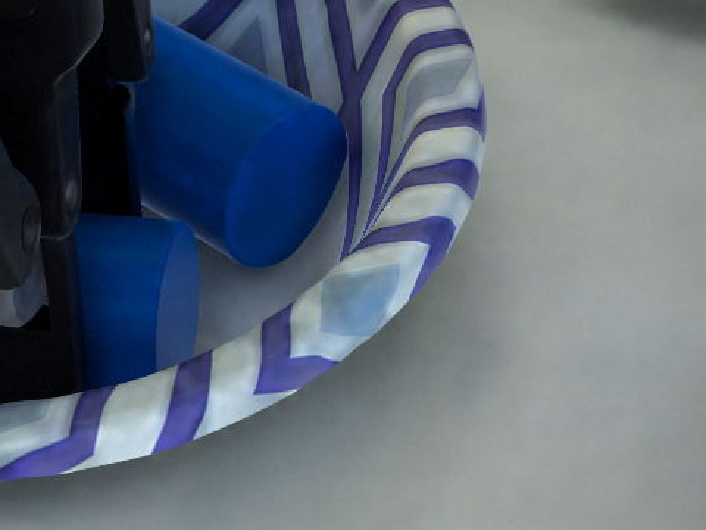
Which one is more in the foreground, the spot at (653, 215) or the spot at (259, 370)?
the spot at (259, 370)
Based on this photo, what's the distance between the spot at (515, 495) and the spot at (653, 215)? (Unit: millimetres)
69 mm
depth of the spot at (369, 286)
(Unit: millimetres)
283 mm
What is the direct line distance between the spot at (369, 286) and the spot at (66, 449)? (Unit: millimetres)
48 mm
